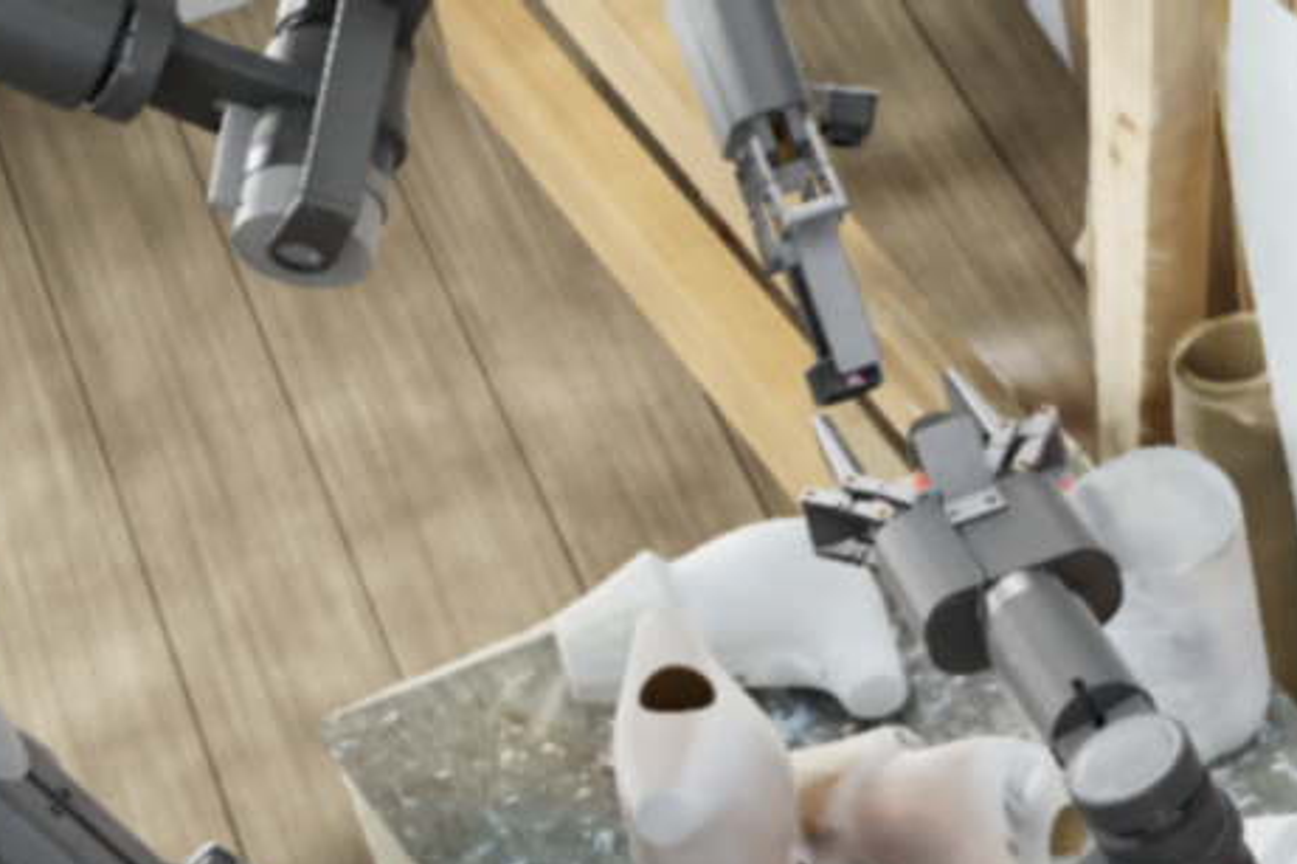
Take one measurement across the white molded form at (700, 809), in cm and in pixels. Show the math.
Physical size ≈ 8.5 cm
Endpoints: (625, 822), (795, 794)
Size in pixels = sqrt((795 - 625)^2 + (822 - 794)^2) = 172 px
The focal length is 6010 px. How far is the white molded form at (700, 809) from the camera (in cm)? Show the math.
Distance = focal length * physical size / size in pixels = 6010 * 8.5 / 172 = 297.0 cm
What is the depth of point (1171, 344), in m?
3.527
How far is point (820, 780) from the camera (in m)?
3.037
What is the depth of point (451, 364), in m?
4.393
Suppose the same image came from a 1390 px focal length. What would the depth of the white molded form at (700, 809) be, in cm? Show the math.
Distance = focal length * physical size / size in pixels = 1390 * 8.5 / 172 = 68.7 cm
